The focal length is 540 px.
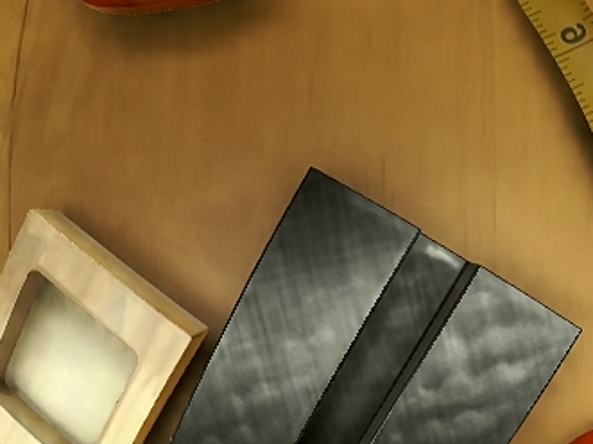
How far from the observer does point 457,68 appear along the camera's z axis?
0.113 meters

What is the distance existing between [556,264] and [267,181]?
0.218 feet

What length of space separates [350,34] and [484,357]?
0.252 feet

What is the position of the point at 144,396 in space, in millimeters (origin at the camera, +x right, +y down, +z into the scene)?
(-35, 37, 113)

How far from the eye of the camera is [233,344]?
0.354ft

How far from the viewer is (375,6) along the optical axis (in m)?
0.117

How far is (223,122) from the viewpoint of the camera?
124 mm

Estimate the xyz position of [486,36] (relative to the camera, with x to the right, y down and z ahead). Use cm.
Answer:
(4.1, -4.3, 11.2)

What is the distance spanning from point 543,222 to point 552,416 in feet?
0.146

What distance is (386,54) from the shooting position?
11.6 cm

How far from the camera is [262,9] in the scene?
0.123 meters

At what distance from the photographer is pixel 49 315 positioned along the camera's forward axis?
0.423 feet

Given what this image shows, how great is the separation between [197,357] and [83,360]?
31mm

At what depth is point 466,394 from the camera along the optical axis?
97 millimetres

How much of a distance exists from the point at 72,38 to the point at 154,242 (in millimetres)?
63

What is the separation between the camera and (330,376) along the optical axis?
0.103m

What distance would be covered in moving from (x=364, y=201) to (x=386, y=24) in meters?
0.044

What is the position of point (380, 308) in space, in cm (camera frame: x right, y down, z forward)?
(1.8, 1.8, 11.1)
